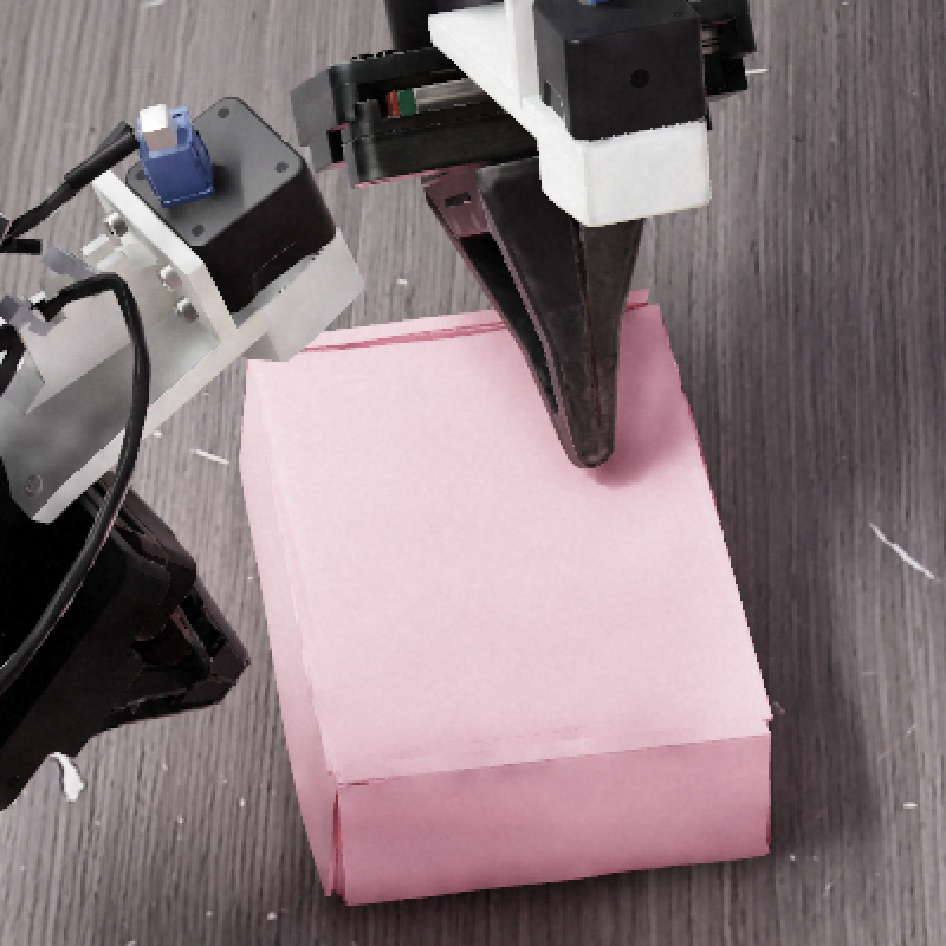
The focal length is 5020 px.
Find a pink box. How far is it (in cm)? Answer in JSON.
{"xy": [464, 580], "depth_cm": 117.5}
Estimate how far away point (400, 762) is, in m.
1.132
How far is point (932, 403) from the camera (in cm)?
127.1
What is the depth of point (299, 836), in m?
1.175
